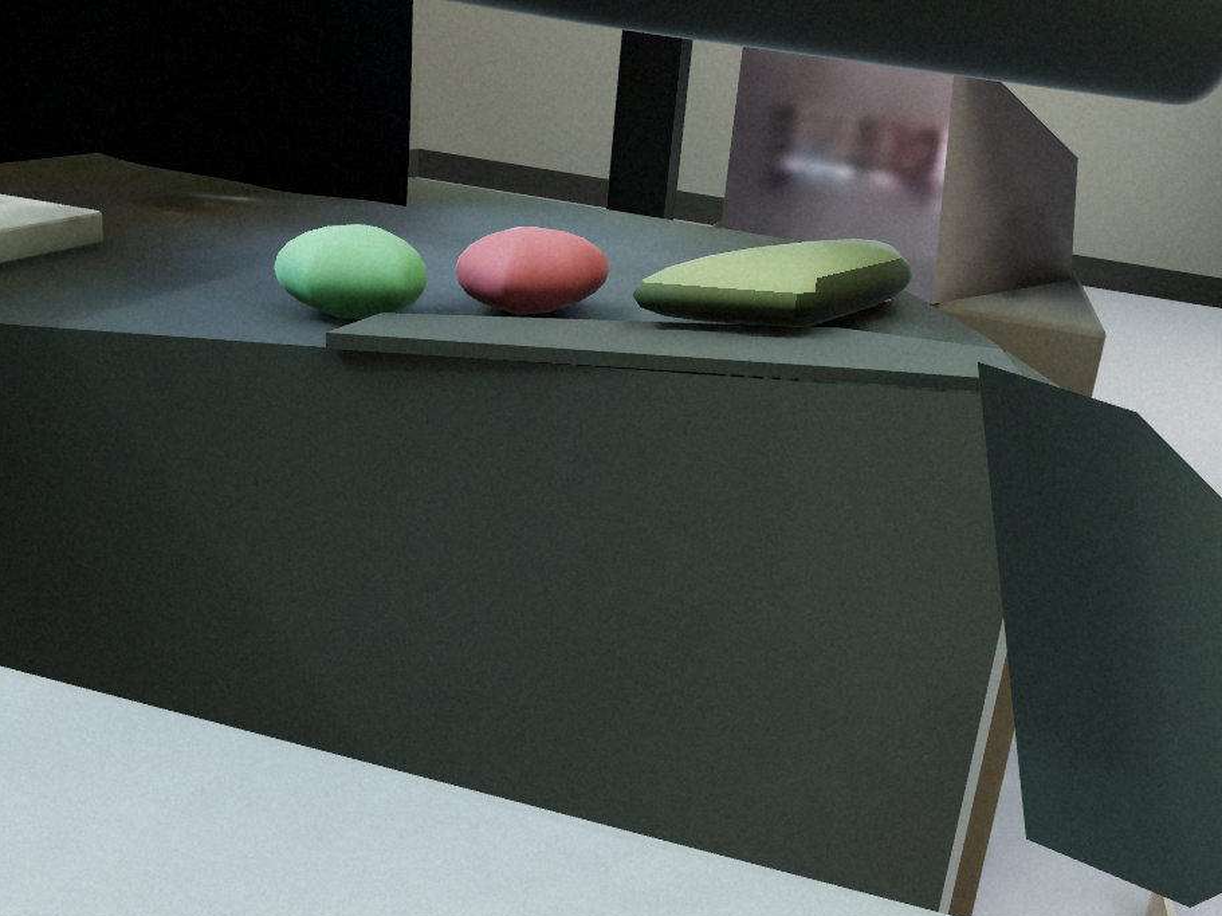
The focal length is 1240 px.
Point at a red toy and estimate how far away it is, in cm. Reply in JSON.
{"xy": [545, 284], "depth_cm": 42.5}
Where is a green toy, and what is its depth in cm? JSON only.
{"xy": [345, 284], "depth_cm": 38.6}
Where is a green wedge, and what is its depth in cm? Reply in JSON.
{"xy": [814, 271], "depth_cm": 44.9}
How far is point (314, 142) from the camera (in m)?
0.59
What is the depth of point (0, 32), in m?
0.62
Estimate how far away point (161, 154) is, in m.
0.61
